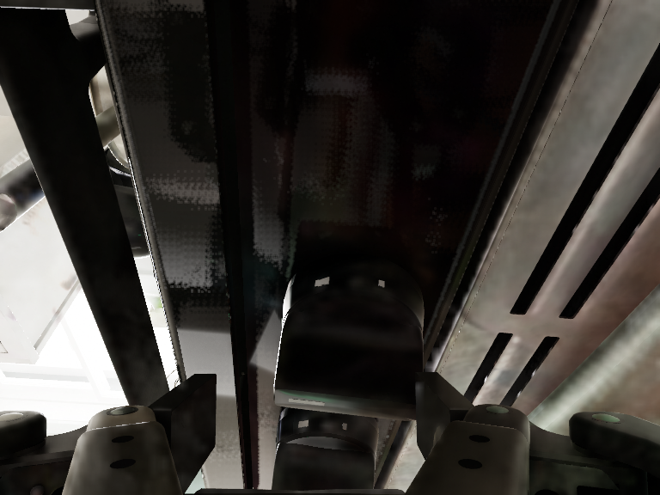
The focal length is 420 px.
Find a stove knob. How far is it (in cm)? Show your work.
Location: (332, 351)
Edges: (344, 414), (362, 254)
Apparent size = √((362 - 344)² + (414 - 254)²) = 161 px
Physical size ≈ 5.1 cm
Depth = focal length × physical size / apparent size = 420 × 5.1 / 161 = 13.3 cm
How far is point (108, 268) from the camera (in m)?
0.165
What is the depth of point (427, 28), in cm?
10.1
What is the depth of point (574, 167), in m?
0.119
